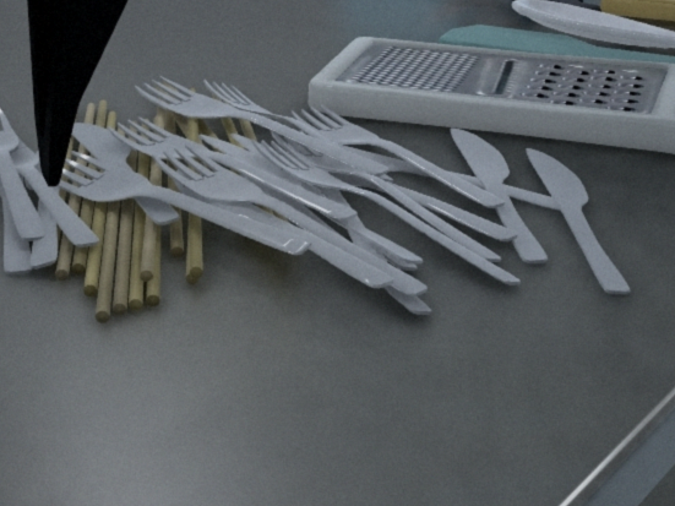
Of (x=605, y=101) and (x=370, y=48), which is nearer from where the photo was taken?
(x=605, y=101)

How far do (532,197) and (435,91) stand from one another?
0.12 metres

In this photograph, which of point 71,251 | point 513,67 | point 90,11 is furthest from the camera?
point 513,67

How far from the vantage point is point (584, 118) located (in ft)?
2.24

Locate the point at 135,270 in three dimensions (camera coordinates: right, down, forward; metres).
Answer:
(-0.082, 0.007, 0.523)

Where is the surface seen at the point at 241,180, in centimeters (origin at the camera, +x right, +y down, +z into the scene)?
(-4.3, -3.3, 58.4)

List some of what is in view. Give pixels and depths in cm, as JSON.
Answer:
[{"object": "white spoon", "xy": [551, 12], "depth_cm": 91.7}, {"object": "white knife", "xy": [566, 183], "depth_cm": 62.6}, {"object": "white fork", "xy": [461, 186], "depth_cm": 61.1}, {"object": "white framed grater", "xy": [437, 90], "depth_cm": 71.9}]

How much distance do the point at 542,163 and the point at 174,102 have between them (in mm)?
195

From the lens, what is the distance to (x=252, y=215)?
551 millimetres

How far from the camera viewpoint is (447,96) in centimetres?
70.3

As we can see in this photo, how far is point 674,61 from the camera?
2.627 ft

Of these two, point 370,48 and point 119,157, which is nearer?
point 119,157

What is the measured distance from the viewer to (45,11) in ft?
1.33

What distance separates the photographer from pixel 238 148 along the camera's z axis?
627 mm

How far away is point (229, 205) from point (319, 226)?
0.05m

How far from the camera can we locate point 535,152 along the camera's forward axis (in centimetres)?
66.0

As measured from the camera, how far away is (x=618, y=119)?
677mm

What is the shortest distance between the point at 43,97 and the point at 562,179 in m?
0.30
